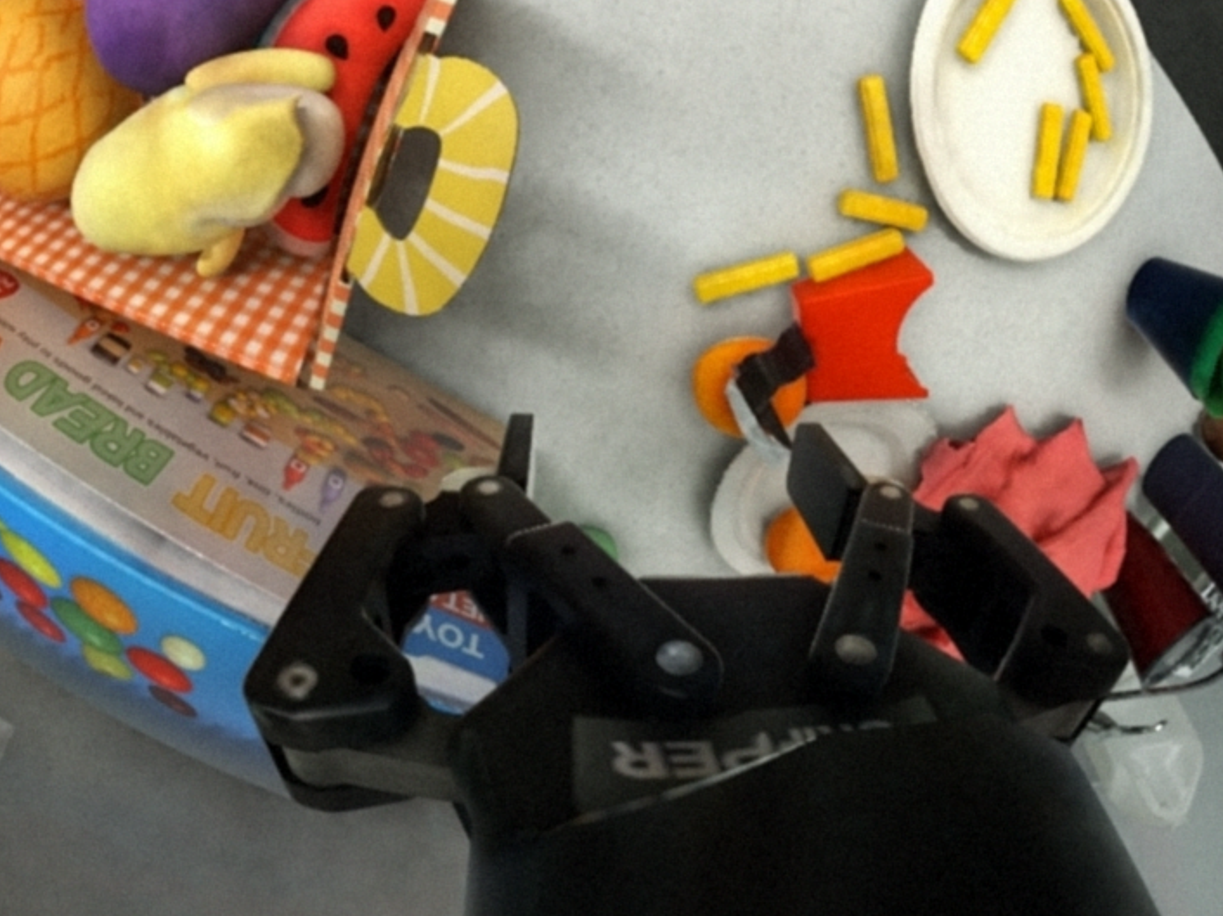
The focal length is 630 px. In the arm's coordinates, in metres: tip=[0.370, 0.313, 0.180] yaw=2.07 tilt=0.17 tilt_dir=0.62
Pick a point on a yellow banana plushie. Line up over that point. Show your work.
Yellow banana plushie: pixel (253, 118)
Spot straight below the gripper: (619, 264)
Gap right in the picture ≈ -0.120 m
Gap up in the picture ≈ 0.085 m
Picture right, in the arm's axes = (cos(yaw), sin(yaw)) = (cos(2.07), sin(2.07)) = (-0.479, 0.878)
Picture up, in the arm's axes = (-sin(yaw), cos(yaw)) = (-0.878, -0.479)
Move = gap right × picture right + gap up × picture up = -0.120 × (-0.479, 0.878) + 0.085 × (-0.878, -0.479) = (-0.017, -0.146) m
Target = tip + move = (0.370, 0.313) + (-0.017, -0.146) = (0.353, 0.167) m
Length of the move = √((-0.017)² + (-0.146)²) = 0.147 m
Lined up before the move (within 0.02 m)? 0.147 ≥ 0.02, so no
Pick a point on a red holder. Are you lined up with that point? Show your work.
Red holder: pixel (858, 317)
Spot straight below the gripper: (619, 264)
Gap right in the picture ≈ 0.115 m
Gap up in the picture ≈ -0.008 m
Picture right, in the arm's axes = (cos(yaw), sin(yaw)) = (cos(2.07), sin(2.07)) = (-0.479, 0.878)
Picture up, in the arm's axes = (-sin(yaw), cos(yaw)) = (-0.878, -0.479)
Move = gap right × picture right + gap up × picture up = 0.115 × (-0.479, 0.878) + (-0.008) × (-0.878, -0.479) = (-0.048, 0.105) m
Target = tip + move = (0.370, 0.313) + (-0.048, 0.105) = (0.322, 0.418) m
Length of the move = √((-0.048)² + 0.105²) = 0.115 m
Lined up (within 0.02 m)? 0.115 ≥ 0.02, so no
